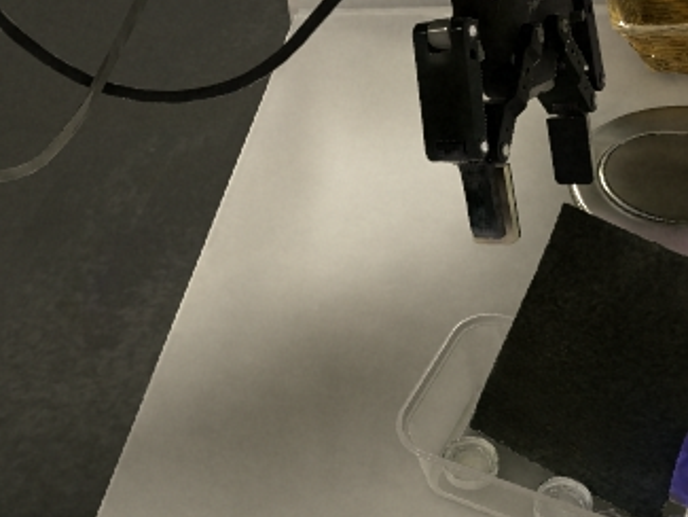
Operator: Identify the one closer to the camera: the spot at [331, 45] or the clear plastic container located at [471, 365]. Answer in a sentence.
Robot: Comparing the spot at [331, 45] with the clear plastic container located at [471, 365], the nearer to the camera is the clear plastic container located at [471, 365].
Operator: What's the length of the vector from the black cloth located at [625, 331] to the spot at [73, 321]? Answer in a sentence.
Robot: The black cloth located at [625, 331] and the spot at [73, 321] are 66 inches apart.
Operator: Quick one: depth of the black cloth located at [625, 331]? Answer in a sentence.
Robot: Measured from the camera, the black cloth located at [625, 331] is 22 inches away.
